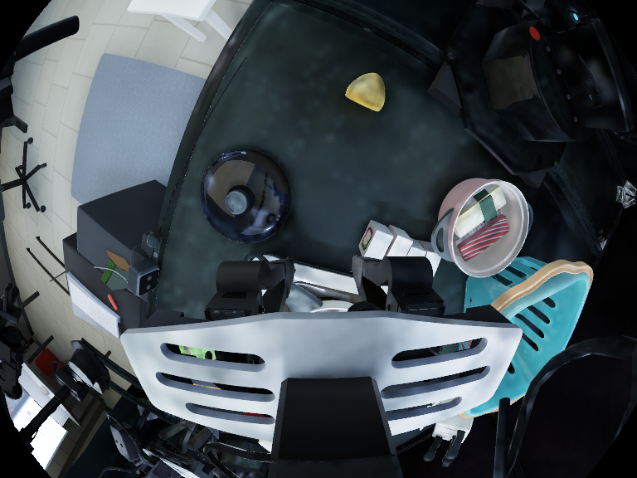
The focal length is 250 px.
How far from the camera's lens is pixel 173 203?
0.286 metres

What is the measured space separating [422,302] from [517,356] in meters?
0.424

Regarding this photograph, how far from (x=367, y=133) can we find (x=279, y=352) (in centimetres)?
24.7

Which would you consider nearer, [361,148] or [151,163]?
[361,148]

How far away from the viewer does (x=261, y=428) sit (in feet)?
0.237

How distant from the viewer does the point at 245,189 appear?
260 millimetres

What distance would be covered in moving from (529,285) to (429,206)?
15.1cm

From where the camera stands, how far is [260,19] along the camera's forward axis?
0.650 feet

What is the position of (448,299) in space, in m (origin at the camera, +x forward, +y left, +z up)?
(0.327, -0.194, -0.090)

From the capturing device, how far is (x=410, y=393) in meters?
0.070

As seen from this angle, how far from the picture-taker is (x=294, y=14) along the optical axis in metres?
0.197

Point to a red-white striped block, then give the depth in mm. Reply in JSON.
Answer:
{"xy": [469, 251], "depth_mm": 261}

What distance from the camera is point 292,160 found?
26.4 centimetres

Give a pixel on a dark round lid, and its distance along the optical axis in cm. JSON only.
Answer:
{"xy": [245, 190], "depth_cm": 26.0}

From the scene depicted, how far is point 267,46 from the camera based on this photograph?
214mm

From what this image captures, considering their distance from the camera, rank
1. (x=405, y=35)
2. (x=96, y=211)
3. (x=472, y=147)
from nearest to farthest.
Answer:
(x=405, y=35) → (x=472, y=147) → (x=96, y=211)

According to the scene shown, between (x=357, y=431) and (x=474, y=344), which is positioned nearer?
(x=357, y=431)

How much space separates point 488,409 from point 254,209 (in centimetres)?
45.5

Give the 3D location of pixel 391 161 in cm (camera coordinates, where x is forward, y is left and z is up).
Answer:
(26.0, -8.3, 8.7)
